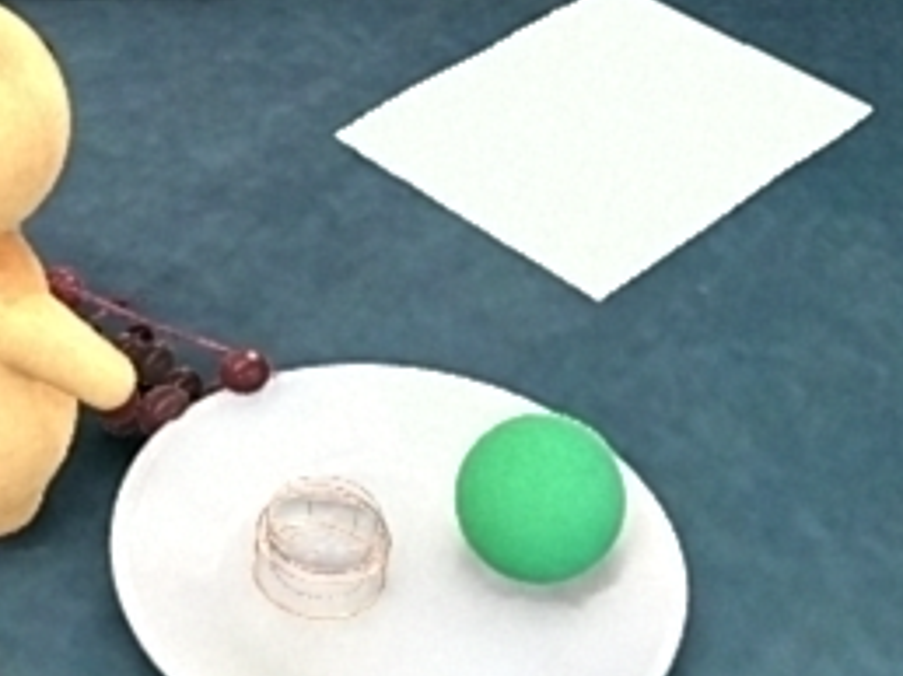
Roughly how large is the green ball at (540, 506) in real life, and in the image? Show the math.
Physical size: about 6.0 cm
Edges: (540, 413), (540, 584)
Size in the image = 584 - 413 = 171 px
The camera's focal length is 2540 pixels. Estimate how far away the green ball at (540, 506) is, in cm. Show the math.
Distance = focal length * physical size / size in the image = 2540 * 6.0 / 171 = 89.1 cm
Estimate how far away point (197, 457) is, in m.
0.934
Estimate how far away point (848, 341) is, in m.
1.037
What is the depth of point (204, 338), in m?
1.014
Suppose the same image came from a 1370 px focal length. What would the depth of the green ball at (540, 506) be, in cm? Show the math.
Distance = focal length * physical size / size in the image = 1370 * 6.0 / 171 = 48.1 cm
